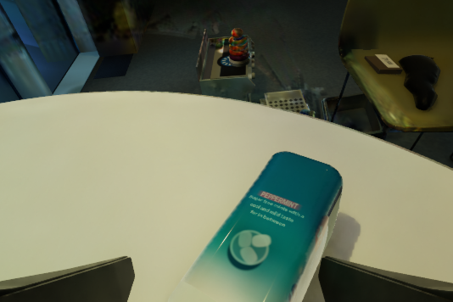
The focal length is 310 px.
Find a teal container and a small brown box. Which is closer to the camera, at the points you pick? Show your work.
Teal container: at (248, 258), depth: about 11.9 cm
Small brown box: at (388, 66), depth: about 93.8 cm
Comparison: 11.9 < 93.8
Answer: teal container
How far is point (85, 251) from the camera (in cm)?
19.7
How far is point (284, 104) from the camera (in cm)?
196.2
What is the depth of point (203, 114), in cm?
28.5
